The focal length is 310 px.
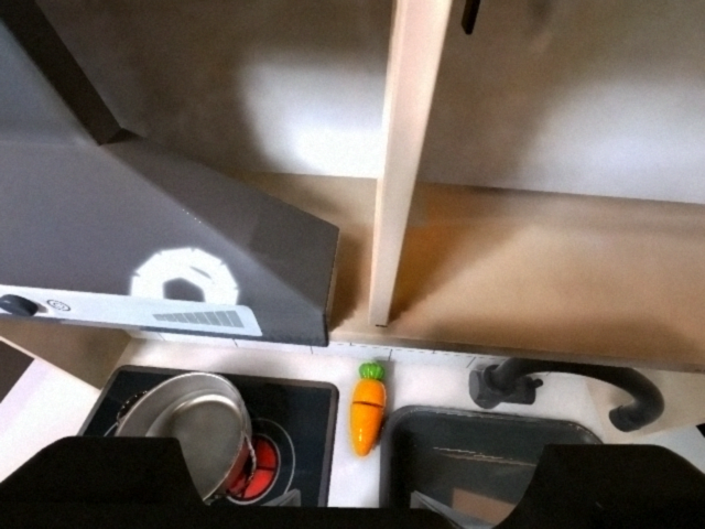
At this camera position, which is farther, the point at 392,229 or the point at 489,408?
the point at 489,408

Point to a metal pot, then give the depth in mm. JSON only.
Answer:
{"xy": [167, 412], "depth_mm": 341}

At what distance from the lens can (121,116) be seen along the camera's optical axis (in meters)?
0.177

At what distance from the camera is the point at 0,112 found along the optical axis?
0.108 m

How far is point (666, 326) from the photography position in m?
0.132

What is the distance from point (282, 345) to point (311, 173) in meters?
0.255

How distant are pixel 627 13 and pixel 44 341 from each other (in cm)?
47.5

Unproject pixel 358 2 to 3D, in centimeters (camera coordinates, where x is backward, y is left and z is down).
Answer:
(-13.1, -0.3, -11.1)

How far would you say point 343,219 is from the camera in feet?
0.561

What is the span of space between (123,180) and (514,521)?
0.495 feet

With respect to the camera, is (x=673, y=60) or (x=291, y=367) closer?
(x=673, y=60)

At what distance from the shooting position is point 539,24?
0.428 feet

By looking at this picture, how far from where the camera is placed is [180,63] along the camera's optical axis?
153 millimetres

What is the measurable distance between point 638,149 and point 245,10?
0.209 m

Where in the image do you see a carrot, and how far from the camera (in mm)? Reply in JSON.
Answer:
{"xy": [365, 417], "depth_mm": 319}

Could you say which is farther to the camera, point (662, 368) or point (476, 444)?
point (476, 444)

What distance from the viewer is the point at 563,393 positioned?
1.214ft

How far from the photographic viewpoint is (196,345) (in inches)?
15.87

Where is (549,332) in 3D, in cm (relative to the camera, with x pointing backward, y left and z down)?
(-12.9, -8.2, 2.8)
